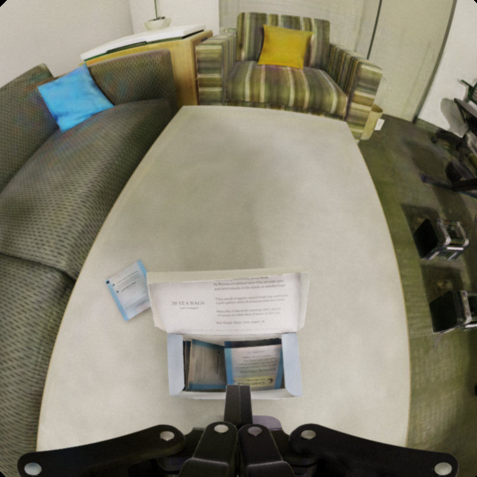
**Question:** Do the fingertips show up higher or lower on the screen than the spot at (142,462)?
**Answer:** Higher.

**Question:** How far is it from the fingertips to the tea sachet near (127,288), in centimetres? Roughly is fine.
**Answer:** 27 cm.

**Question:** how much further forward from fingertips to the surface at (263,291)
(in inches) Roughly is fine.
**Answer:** 3 in.

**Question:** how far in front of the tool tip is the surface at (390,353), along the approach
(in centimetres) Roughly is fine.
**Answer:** 17 cm.

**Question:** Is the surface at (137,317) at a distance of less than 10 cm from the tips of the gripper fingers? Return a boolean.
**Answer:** False

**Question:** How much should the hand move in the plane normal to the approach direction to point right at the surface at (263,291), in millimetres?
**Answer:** Right 22 mm / up 55 mm.

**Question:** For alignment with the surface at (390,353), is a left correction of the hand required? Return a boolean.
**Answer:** False

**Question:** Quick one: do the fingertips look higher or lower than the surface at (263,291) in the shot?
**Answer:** Lower.

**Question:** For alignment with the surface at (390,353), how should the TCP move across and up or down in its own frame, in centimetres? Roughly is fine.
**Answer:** Right 22 cm / down 6 cm.

